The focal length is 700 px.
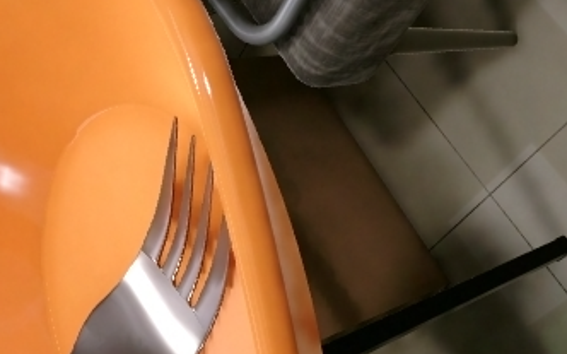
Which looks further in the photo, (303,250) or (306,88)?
(306,88)

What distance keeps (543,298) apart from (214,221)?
3.455 ft

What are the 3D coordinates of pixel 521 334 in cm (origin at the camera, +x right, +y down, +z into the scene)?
(38.2, 25.2, 113.1)

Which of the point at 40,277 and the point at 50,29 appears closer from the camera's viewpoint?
the point at 50,29

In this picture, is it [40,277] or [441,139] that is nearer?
[40,277]

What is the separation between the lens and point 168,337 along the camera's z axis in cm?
15.1

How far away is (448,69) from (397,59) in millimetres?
107

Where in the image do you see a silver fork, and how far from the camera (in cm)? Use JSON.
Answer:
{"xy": [151, 312], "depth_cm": 15.5}

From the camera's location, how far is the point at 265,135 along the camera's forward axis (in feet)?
3.963

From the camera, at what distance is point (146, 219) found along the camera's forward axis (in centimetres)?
15.7

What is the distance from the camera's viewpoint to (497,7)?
1.066 metres

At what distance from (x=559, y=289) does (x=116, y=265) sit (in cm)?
102.2

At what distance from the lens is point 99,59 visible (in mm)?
146

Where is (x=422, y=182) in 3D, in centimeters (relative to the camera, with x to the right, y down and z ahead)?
(24.3, 0.9, 122.7)

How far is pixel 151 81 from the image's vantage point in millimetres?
138

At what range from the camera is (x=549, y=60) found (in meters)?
1.020

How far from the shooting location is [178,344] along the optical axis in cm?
14.9

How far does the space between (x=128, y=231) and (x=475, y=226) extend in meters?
1.062
